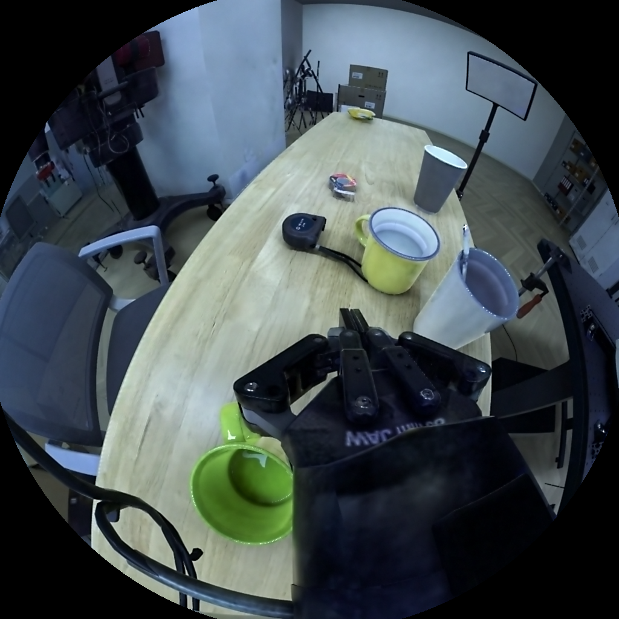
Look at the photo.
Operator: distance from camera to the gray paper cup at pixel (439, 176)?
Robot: Its depth is about 312 millimetres.
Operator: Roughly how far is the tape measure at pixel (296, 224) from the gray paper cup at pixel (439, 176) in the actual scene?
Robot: approx 288 millimetres
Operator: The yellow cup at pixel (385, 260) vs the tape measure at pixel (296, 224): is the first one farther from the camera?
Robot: No
